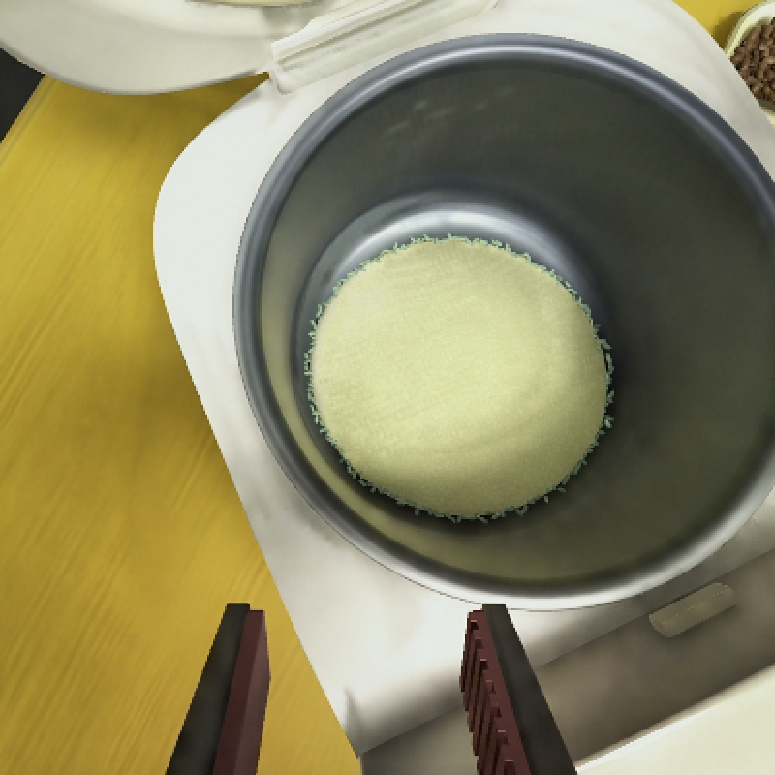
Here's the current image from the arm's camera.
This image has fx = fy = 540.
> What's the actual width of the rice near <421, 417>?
6.2 inches, roughly.
